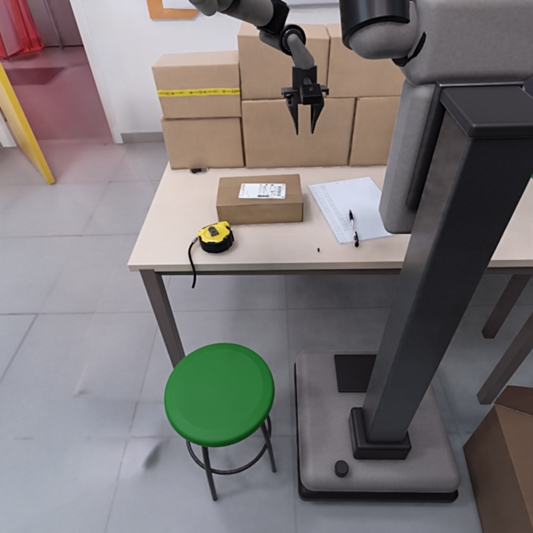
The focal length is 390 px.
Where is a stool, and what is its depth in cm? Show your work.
Location: (216, 378)
Opposite edges: (197, 349), (252, 465)
Size in pixels = √((252 − 197)² + (465 − 349)²) = 128 px
True size ≈ 38.5 cm
Distance = focal length × true size ÷ size in pixels = 390 × 38.5 ÷ 128 = 117.3 cm
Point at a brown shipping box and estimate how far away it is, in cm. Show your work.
Location: (238, 198)
Opposite edges: (216, 201), (302, 197)
Size in pixels = √((302 − 216)² + (201 − 197)²) = 86 px
True size ≈ 24.0 cm
Distance = focal length × true size ÷ size in pixels = 390 × 24.0 ÷ 86 = 108.8 cm
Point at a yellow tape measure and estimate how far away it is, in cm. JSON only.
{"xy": [216, 240], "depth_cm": 101.8}
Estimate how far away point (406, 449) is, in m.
1.121
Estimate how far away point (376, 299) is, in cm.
188.0
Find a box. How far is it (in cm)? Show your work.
Location: (216, 80)
Opposite edges: (195, 52), (198, 117)
Size in pixels = √((198 − 195)² + (117 − 52)²) = 65 px
True size ≈ 19.2 cm
Distance = focal length × true size ÷ size in pixels = 390 × 19.2 ÷ 65 = 115.2 cm
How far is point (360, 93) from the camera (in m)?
1.182
